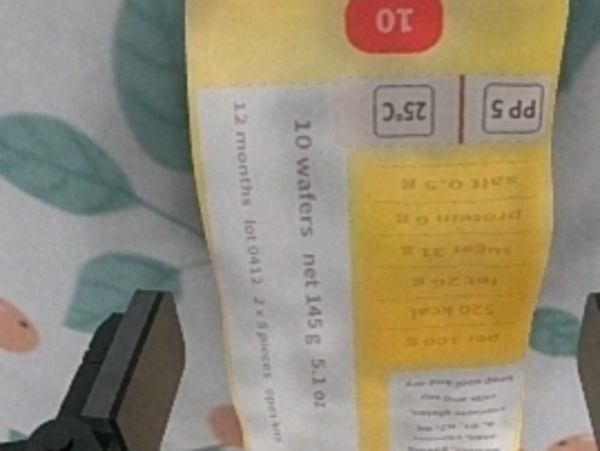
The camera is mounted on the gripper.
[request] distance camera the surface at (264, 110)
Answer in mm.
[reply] 127 mm
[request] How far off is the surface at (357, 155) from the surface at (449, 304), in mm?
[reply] 40 mm
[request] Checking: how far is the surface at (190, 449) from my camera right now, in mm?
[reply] 228 mm
